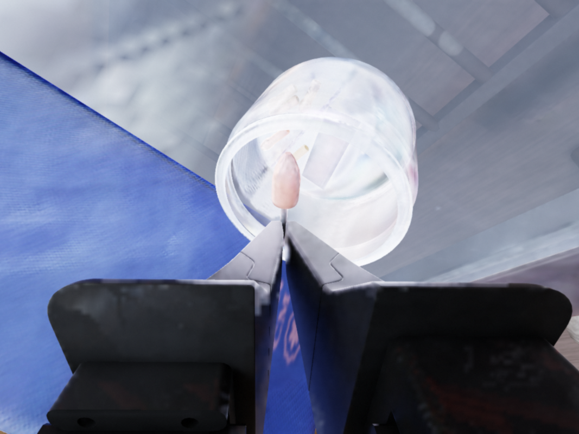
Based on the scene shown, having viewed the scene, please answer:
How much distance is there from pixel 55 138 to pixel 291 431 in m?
0.190

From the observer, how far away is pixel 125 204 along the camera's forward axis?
14.3 cm

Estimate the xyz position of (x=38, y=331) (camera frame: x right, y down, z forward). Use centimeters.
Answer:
(-9.7, 4.4, 10.1)

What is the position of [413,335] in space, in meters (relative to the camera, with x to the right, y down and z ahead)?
(0.018, 0.017, 0.043)

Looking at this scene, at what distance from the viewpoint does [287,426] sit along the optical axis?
0.130 meters

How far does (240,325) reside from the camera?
39mm

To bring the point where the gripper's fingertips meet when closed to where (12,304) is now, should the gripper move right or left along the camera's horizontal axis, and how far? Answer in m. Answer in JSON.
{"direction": "left", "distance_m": 0.104}

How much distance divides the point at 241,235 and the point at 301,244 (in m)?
0.093

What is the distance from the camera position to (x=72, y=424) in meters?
0.036

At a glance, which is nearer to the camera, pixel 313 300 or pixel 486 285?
pixel 486 285

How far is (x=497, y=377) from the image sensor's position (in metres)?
0.037

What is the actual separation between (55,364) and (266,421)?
9.0 cm

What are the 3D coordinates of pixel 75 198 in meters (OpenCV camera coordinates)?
(-0.107, -0.009, 0.132)

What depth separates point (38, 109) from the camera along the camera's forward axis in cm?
14.6

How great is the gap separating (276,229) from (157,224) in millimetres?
83

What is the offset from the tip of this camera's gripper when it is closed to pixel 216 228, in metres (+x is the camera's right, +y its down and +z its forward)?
(-0.040, 0.000, 0.052)

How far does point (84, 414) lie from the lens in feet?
0.116

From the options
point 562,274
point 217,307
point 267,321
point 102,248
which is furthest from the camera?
point 562,274

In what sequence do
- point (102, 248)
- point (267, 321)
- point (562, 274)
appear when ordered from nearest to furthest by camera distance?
1. point (267, 321)
2. point (102, 248)
3. point (562, 274)

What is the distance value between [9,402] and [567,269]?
248 millimetres

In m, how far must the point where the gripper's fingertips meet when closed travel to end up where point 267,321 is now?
0.055

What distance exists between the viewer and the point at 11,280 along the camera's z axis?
10.4 centimetres

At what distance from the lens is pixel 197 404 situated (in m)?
0.037

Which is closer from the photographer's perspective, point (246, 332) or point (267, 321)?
point (246, 332)

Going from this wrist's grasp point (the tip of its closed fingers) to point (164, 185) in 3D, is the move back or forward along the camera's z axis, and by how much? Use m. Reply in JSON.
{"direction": "forward", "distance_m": 0.048}

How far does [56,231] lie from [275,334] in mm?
118

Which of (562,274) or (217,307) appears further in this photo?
(562,274)
